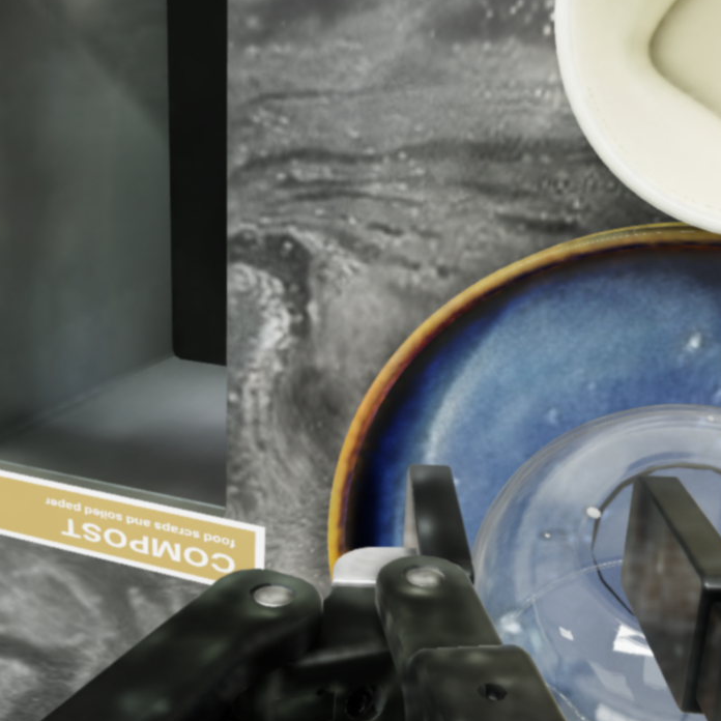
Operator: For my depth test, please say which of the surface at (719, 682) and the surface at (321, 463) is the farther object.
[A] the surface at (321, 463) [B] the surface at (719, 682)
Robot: A
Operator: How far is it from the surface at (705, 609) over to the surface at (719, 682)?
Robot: 9 mm.
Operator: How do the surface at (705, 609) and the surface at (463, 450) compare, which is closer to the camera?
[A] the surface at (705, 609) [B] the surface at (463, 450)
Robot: A
